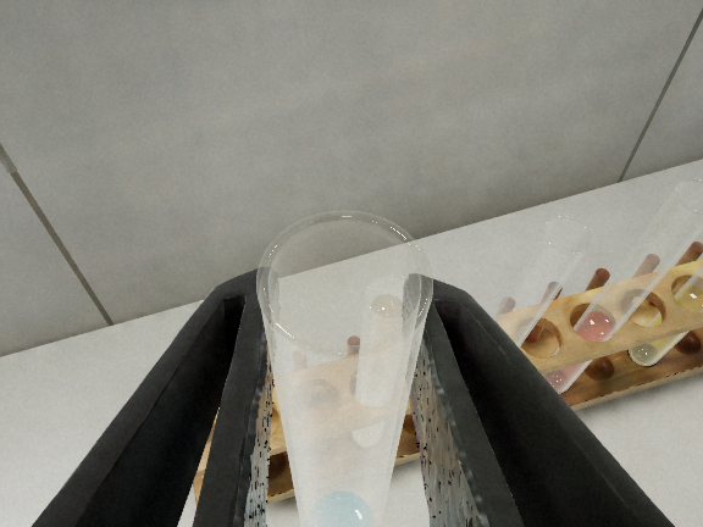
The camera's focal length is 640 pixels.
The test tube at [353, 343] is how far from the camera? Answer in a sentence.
The test tube at [353, 343] has a depth from the camera of 9 centimeters.
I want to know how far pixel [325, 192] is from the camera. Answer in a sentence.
In this image, the depth of pixel [325, 192] is roughly 40 centimeters.
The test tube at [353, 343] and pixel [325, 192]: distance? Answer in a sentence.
The estimated distance from pixel [325, 192] to the test tube at [353, 343] is 32 centimeters.
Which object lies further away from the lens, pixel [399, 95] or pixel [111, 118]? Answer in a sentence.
Out of pixel [399, 95] and pixel [111, 118], the one further from the camera is pixel [399, 95].
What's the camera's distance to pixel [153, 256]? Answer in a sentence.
Pixel [153, 256] sits 39 centimeters from the camera.
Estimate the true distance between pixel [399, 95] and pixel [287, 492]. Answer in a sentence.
A straight line from pixel [399, 95] to pixel [287, 492] would be 23 centimeters long.
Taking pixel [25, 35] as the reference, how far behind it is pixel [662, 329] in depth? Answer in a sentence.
Pixel [662, 329] sits deeper in the scene than pixel [25, 35], by 6 centimeters.
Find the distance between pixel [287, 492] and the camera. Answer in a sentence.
Measured from the camera, pixel [287, 492] is 35 centimeters away.
